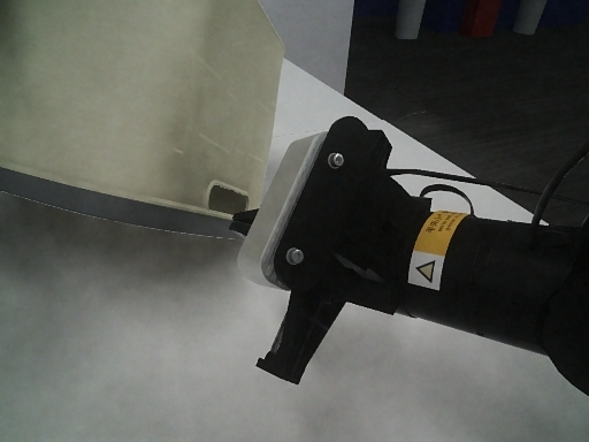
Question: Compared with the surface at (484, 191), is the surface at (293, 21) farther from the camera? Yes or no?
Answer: yes

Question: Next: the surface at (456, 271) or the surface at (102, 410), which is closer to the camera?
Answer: the surface at (456, 271)

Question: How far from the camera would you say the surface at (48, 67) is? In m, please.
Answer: approx. 0.291 m

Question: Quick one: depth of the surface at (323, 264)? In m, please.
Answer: approx. 0.181 m

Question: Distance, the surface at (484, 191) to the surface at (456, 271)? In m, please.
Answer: approx. 0.477 m

